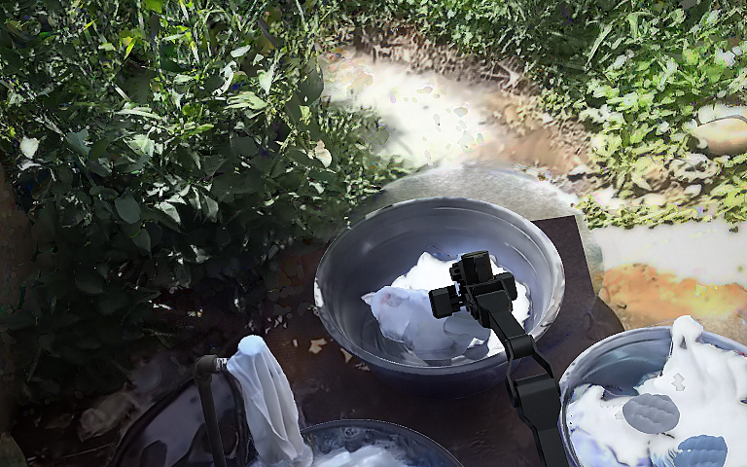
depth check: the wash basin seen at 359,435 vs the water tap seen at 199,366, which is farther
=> The wash basin
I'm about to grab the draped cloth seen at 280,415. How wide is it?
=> 0.3 ft
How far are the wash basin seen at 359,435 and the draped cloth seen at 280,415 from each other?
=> 0.9 ft
